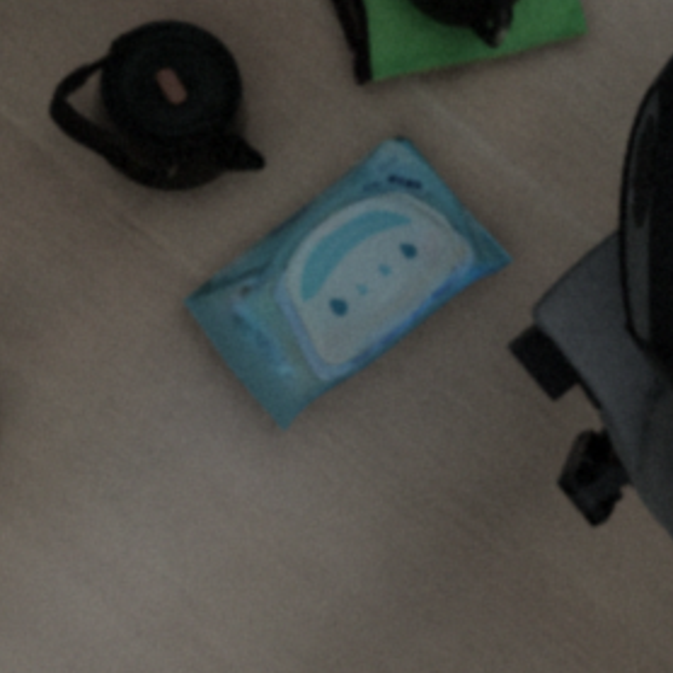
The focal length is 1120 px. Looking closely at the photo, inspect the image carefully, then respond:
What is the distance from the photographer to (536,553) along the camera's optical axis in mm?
684

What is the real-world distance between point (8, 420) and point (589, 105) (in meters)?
0.42

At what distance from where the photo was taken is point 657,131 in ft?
0.94

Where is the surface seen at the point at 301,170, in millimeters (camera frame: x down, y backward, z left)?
(-104, -700, 22)

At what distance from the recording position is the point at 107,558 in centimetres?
64.5

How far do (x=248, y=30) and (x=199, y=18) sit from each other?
31mm

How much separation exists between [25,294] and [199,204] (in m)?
0.12

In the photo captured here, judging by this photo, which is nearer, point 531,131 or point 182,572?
point 182,572

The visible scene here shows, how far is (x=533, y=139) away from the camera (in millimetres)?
728

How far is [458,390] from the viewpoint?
69.3 centimetres

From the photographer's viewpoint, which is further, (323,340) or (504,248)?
(504,248)

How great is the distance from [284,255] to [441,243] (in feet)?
0.30

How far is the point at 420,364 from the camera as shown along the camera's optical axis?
692 millimetres

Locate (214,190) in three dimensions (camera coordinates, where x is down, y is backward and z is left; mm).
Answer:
(-90, -689, 75)

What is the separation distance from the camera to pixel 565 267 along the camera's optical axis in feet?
2.35

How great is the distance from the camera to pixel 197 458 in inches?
26.03

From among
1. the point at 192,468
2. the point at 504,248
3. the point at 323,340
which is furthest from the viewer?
the point at 504,248

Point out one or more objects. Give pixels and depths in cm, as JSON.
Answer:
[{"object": "black kettle", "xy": [144, 165], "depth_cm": 57.9}]
